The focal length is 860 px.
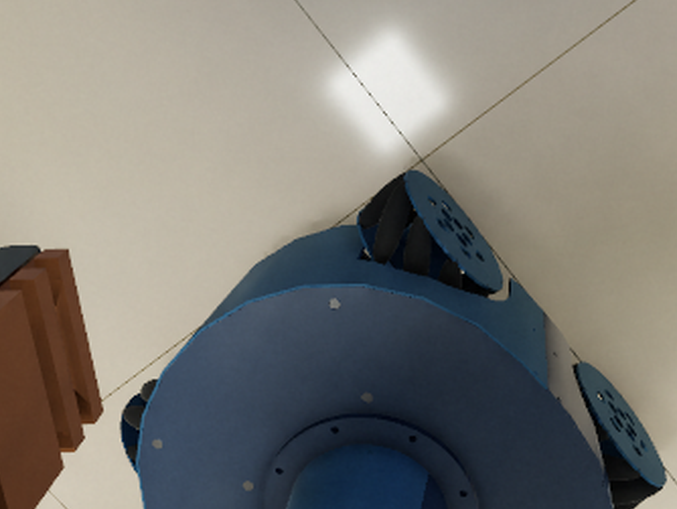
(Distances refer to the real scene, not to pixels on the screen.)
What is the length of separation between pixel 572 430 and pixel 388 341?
22.3 centimetres

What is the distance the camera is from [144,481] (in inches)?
41.35

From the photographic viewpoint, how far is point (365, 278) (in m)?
0.925

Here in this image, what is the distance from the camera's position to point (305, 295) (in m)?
0.929

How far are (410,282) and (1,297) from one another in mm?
874

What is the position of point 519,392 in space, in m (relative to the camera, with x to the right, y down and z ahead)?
(0.197, 0.149, 0.917)

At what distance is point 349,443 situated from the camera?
967 mm

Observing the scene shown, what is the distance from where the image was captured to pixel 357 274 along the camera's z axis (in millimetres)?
939

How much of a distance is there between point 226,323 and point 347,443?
18.9 centimetres

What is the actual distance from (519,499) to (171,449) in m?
0.404

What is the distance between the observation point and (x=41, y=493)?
7.0cm

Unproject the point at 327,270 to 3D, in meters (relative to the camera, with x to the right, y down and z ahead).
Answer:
(-0.010, 0.018, 0.962)

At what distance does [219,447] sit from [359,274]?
0.866 feet

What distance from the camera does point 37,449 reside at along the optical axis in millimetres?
70

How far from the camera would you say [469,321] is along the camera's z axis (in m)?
0.901

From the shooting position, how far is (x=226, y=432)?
1006 millimetres

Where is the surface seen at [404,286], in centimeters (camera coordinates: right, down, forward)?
(7.3, 3.5, 92.0)
